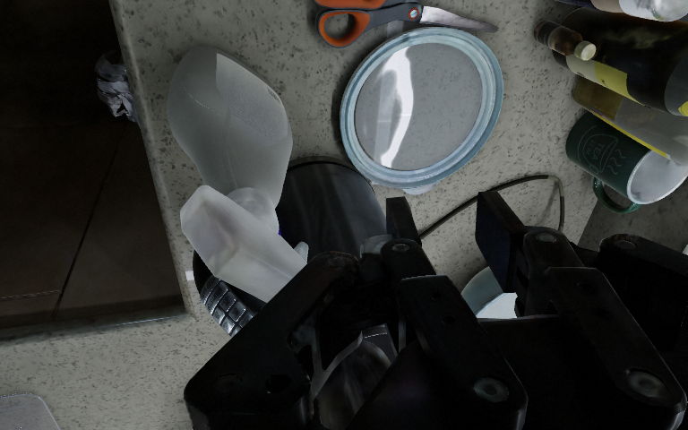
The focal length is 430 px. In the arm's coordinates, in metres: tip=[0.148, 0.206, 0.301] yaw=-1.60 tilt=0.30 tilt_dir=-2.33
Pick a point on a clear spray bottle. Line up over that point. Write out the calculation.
Clear spray bottle: pixel (223, 136)
Spot straight below the gripper: (305, 32)
Gap right in the picture ~ -0.085 m
Gap up in the picture ~ -0.021 m
Picture right, in the arm's axes = (cos(yaw), sin(yaw)) = (cos(-1.60), sin(-1.60)) = (-0.029, -1.000)
Picture up, in the arm's axes = (-sin(yaw), cos(yaw)) = (1.000, -0.029)
Move = gap right * picture right + gap up * picture up = -0.085 * (-0.029, -1.000) + (-0.021) * (1.000, -0.029) = (-0.019, 0.086) m
New position = tip + move = (0.148, 0.206) + (-0.019, 0.086) = (0.129, 0.292) m
Distance to move = sqrt((-0.019)**2 + 0.086**2) = 0.088 m
Lined up already (within 0.02 m)? 0.088 >= 0.02, so no
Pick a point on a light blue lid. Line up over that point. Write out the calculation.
Light blue lid: pixel (426, 133)
Spot straight below the gripper: (305, 32)
Gap right in the picture ~ 0.130 m
Gap up in the picture ~ -0.128 m
Picture right, in the arm's axes = (cos(yaw), sin(yaw)) = (cos(-1.60), sin(-1.60)) = (-0.029, -1.000)
Picture up, in the arm's axes = (-sin(yaw), cos(yaw)) = (1.000, -0.029)
Move = gap right * picture right + gap up * picture up = 0.130 * (-0.029, -1.000) + (-0.128) * (1.000, -0.029) = (-0.132, -0.126) m
New position = tip + move = (0.148, 0.206) + (-0.132, -0.126) = (0.016, 0.080) m
Distance to move = sqrt((-0.132)**2 + (-0.126)**2) = 0.182 m
Lined up already (within 0.02 m)? 0.182 >= 0.02, so no
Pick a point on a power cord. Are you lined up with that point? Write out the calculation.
Power cord: pixel (497, 188)
Spot straight below the gripper: (305, 32)
Gap right in the picture ~ 0.236 m
Gap up in the picture ~ -0.226 m
Picture right, in the arm's axes = (cos(yaw), sin(yaw)) = (cos(-1.60), sin(-1.60)) = (-0.029, -1.000)
Picture up, in the arm's axes = (-sin(yaw), cos(yaw)) = (1.000, -0.029)
Move = gap right * picture right + gap up * picture up = 0.236 * (-0.029, -1.000) + (-0.226) * (1.000, -0.029) = (-0.233, -0.229) m
New position = tip + move = (0.148, 0.206) + (-0.233, -0.229) = (-0.085, -0.023) m
Distance to move = sqrt((-0.233)**2 + (-0.229)**2) = 0.327 m
Lined up (within 0.02 m)? 0.327 >= 0.02, so no
